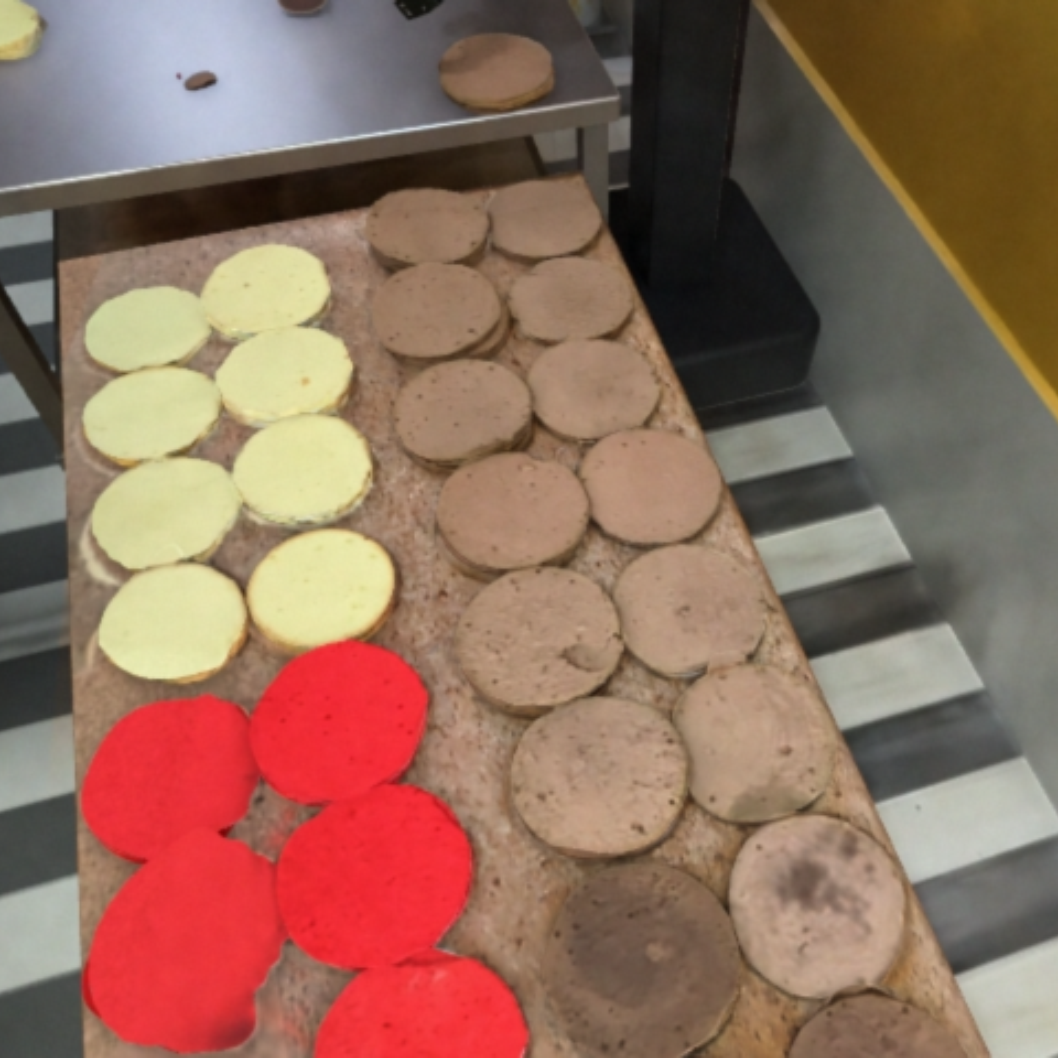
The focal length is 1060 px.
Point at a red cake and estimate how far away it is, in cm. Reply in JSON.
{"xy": [375, 913], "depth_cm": 88.5}
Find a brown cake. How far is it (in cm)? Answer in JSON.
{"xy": [660, 953], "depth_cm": 87.6}
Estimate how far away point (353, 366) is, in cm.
128.2
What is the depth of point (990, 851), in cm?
180.7
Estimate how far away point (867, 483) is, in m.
2.276
